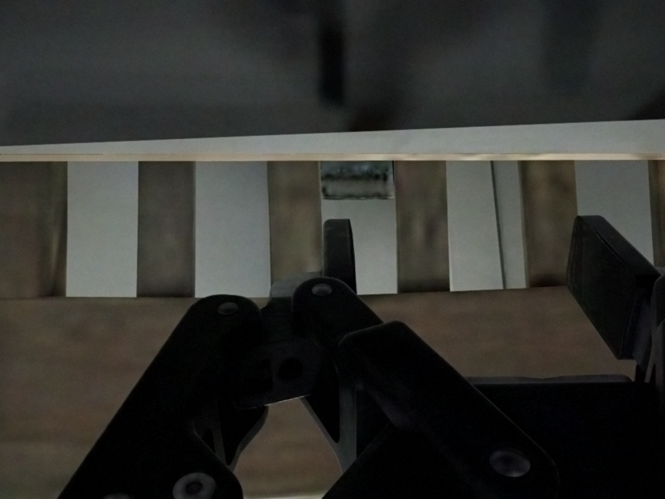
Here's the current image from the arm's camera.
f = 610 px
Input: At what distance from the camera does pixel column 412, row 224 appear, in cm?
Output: It's roughly 30.0 cm from the lens.
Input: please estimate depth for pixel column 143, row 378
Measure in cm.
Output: Roughly 9.8 cm from the viewpoint.
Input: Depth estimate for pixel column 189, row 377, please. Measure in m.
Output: Estimated at 0.098 m.
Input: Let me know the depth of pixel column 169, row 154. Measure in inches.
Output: 8.4 in, roughly.
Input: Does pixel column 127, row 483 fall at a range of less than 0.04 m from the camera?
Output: No.
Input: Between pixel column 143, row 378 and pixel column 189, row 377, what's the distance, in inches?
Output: Roughly 0.3 in in a straight line.
